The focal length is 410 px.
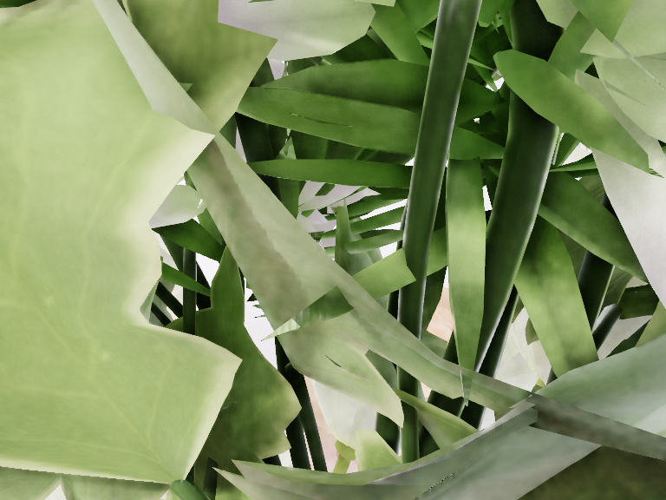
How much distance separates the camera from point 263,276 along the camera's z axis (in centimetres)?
2.9

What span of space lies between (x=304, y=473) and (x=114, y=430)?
0.03m

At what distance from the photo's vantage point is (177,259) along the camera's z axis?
0.189ft

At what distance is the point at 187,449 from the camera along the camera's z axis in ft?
0.13

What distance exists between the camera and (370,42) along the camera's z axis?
3.4cm

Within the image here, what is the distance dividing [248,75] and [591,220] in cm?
2.7

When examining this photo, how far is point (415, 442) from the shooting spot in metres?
0.04

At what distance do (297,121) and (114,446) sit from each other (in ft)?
0.13

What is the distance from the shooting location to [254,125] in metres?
0.04

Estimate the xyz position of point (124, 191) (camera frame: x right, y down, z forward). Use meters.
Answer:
(-0.011, -0.003, 0.021)

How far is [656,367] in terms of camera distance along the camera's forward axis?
0.055 feet

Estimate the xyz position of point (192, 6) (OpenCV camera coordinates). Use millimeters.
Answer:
(-6, -10, 17)

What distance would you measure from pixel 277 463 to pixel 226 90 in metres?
0.06

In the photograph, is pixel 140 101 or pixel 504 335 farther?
pixel 504 335

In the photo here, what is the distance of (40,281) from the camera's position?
0.108 feet

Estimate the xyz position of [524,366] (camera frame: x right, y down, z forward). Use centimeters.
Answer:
(4.7, 2.9, 10.2)

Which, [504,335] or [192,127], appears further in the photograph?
[504,335]

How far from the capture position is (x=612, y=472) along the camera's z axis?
2.3cm

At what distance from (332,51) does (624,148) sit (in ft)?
0.05
